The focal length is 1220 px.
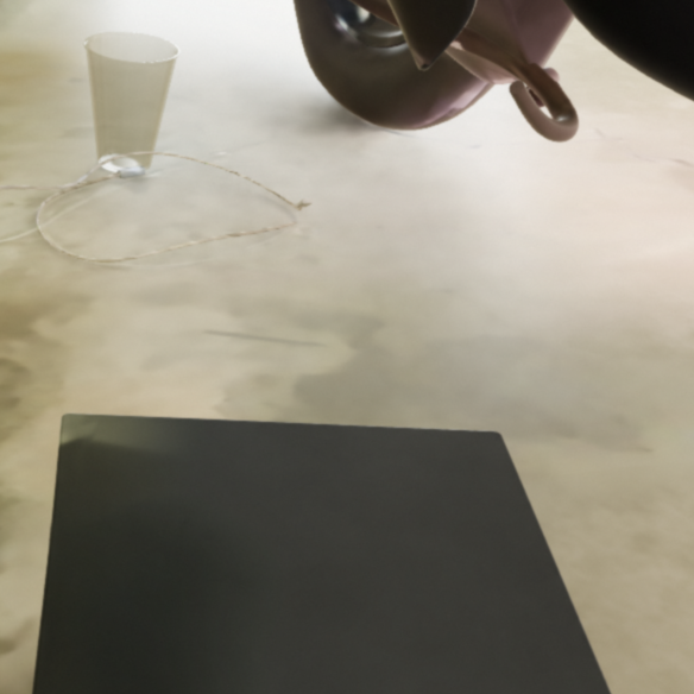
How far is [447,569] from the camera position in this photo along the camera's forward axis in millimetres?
524

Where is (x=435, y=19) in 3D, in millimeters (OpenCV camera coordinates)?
(56, -211, 802)

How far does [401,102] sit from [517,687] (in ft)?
2.886

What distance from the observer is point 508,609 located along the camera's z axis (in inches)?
20.01

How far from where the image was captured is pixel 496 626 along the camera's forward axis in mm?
498

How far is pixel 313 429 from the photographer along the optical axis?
1.972ft

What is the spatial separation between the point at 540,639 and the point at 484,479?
10.6 cm

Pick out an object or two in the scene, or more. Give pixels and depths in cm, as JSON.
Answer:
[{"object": "translucent plastic cup", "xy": [115, 84], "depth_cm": 109.0}]

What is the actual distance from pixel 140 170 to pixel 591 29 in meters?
0.473

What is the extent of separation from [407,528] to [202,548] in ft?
0.307

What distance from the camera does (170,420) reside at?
591 millimetres

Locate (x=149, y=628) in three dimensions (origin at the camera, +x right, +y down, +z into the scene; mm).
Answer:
(-77, 110, 469)

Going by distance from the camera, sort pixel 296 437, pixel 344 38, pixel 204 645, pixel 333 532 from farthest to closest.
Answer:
pixel 344 38
pixel 296 437
pixel 333 532
pixel 204 645

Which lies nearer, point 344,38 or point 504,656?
point 504,656

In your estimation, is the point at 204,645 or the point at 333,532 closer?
the point at 204,645

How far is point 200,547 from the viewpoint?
51.4 centimetres

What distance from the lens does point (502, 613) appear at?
505 millimetres

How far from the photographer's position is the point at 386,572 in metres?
0.517
